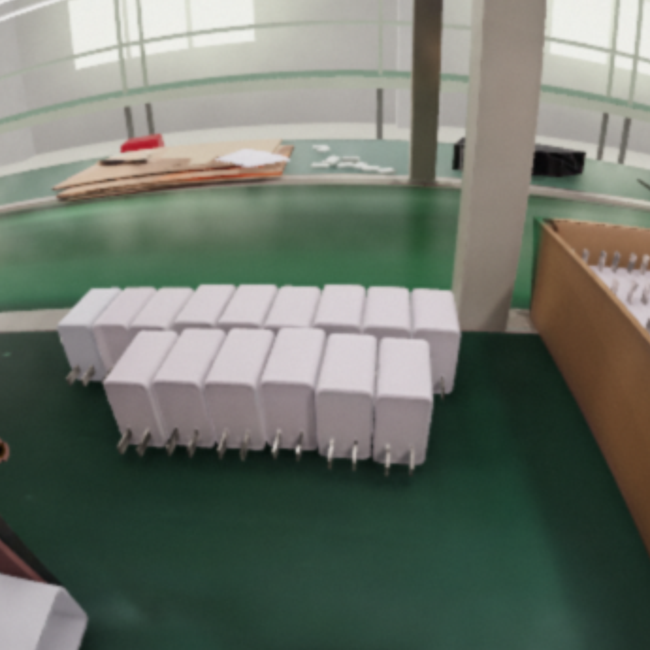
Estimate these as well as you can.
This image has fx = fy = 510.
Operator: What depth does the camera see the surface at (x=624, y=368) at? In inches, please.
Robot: 9.0 inches
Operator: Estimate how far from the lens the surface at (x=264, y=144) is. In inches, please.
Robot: 38.2 inches
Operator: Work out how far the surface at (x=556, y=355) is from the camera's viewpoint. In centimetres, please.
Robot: 33.3 centimetres
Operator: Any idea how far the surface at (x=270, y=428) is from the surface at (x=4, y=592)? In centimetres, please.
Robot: 15.8 centimetres
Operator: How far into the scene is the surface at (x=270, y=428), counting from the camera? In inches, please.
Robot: 10.5 inches
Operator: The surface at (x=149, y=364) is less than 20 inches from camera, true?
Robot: yes
